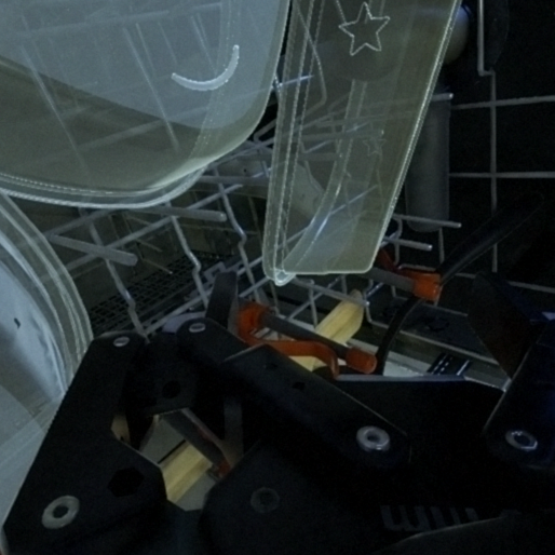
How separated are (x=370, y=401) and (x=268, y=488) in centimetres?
3.1

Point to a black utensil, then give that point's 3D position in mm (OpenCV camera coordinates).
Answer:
(483, 235), at (167, -33, 346)

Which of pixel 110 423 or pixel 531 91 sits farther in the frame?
pixel 531 91

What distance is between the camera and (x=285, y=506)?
68 mm

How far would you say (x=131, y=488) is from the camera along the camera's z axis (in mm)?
72

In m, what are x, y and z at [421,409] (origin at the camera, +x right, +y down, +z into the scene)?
(0.030, 0.028, 0.089)

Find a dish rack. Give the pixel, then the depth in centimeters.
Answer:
(428, 211), 38.3 centimeters

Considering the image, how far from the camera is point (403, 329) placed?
40.7cm

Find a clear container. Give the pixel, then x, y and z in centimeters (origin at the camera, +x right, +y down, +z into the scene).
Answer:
(334,213), at (2.8, -3.1, 21.1)

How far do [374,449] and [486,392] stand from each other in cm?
3.9

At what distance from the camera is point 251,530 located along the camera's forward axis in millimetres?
65

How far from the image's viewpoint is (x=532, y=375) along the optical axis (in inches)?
3.48

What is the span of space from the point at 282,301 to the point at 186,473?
36.7 cm

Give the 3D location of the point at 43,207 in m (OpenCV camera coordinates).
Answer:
(-0.131, -0.038, 0.241)

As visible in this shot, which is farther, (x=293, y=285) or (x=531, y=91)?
(x=531, y=91)

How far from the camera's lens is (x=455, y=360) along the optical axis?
0.391 m

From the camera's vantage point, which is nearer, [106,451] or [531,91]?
[106,451]

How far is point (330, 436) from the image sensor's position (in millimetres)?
73

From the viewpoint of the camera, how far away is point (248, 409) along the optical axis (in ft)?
0.311

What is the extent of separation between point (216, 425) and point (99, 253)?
95 millimetres
